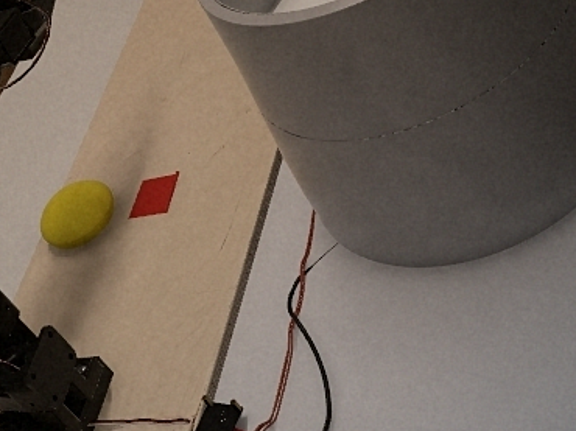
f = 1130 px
Input: Width across the yellow ball, please. Measure in meters.
Output: ~0.076 m
Input: Tell me the distance from the viewpoint to the yellow ball. Measure in meters.
Output: ~1.043 m
